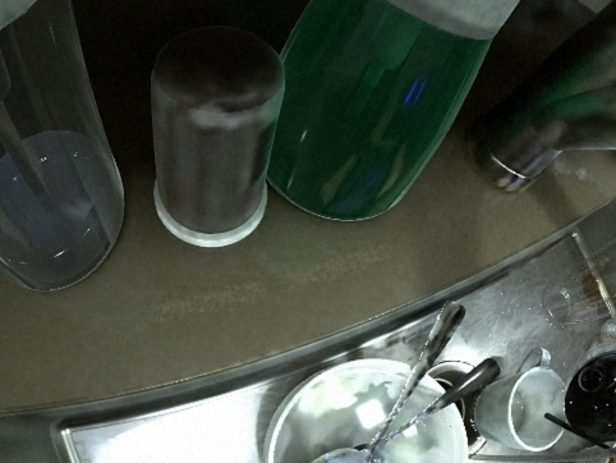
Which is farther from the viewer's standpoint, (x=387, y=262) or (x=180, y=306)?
(x=387, y=262)

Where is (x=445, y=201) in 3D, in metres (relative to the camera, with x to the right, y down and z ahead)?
(0.073, -0.015, 0.179)

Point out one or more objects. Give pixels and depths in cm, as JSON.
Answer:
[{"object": "clear soap dispenser", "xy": [13, 169], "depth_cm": 6.1}]

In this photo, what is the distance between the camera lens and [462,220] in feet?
0.577

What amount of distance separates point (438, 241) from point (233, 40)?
130 mm

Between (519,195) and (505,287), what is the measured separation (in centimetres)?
24.2

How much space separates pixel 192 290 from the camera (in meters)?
0.128

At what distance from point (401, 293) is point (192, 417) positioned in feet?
0.711

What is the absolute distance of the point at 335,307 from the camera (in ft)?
0.456

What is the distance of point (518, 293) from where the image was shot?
0.397m

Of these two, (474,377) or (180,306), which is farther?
(474,377)

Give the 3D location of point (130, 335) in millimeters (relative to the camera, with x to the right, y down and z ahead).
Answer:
(-64, 38, 114)

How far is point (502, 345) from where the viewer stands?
36.6cm

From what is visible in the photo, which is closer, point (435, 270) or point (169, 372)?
point (169, 372)

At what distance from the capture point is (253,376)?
28.1 centimetres

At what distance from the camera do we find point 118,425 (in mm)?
236

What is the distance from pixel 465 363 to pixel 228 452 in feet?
0.852

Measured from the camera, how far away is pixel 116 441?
9.04 inches
